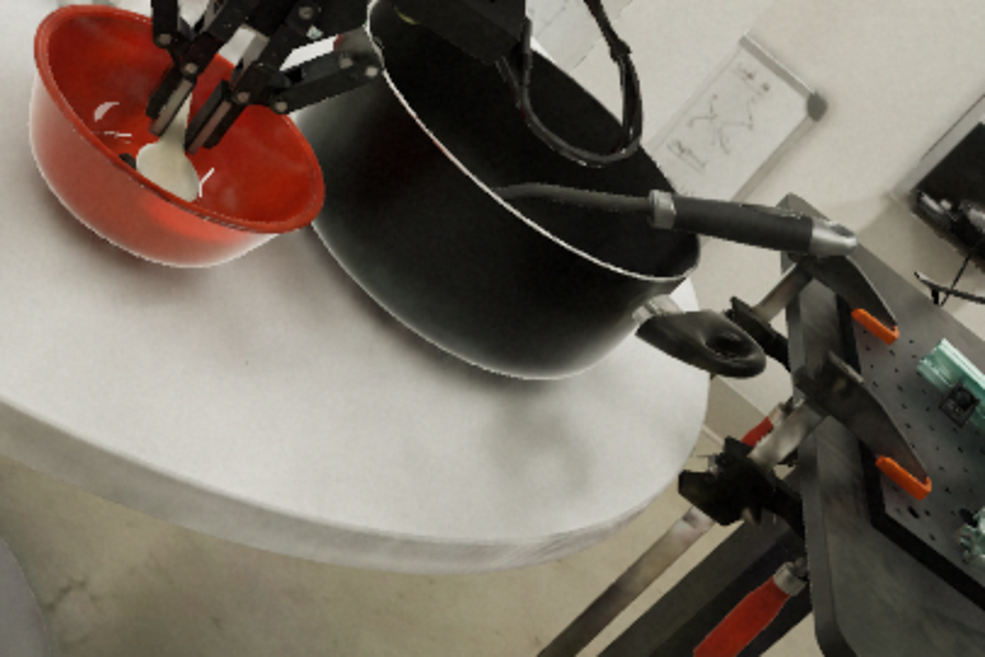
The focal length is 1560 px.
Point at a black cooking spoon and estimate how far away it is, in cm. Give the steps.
Location: (679, 217)
Opposite edges: (512, 184), (858, 242)
Span in pixels = √((858 - 512)² + (242 - 184)²) = 351 px
Actual span ≈ 21.1 cm
Distance = focal length · actual span / span in pixels = 1560 · 21.1 / 351 = 93.8 cm
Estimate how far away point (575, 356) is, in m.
0.872
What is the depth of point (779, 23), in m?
2.530
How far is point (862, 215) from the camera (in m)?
2.595
